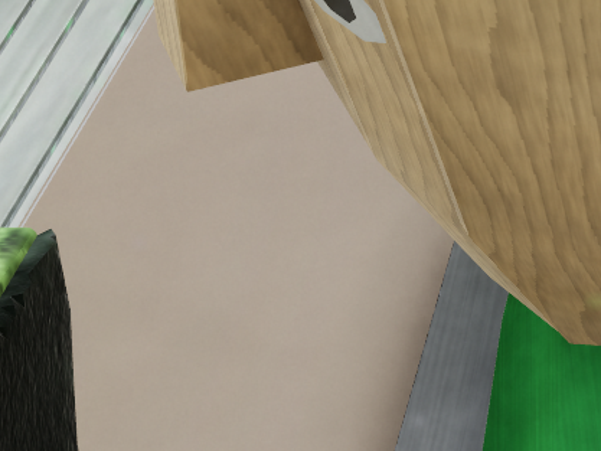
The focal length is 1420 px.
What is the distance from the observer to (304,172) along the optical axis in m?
0.408

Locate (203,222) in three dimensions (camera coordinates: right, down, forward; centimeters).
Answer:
(-2.7, -0.1, 40.9)

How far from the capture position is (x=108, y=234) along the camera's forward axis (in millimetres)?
417

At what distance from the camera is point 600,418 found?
0.271 meters

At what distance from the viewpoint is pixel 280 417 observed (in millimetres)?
363

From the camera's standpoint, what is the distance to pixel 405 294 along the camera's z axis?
1.223 feet

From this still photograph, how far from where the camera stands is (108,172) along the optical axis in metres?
0.432

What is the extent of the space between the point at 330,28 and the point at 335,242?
20.8 cm

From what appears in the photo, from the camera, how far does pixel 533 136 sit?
0.167 metres

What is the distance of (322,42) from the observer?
0.198 meters

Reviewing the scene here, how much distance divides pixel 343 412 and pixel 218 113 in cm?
11.6

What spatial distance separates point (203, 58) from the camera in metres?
0.201

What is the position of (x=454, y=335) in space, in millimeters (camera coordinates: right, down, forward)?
(37, 27, 344)

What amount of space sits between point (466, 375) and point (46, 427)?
26.9 centimetres

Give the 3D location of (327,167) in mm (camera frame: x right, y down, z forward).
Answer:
(8, -16, 407)

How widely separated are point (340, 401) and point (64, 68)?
0.372 meters
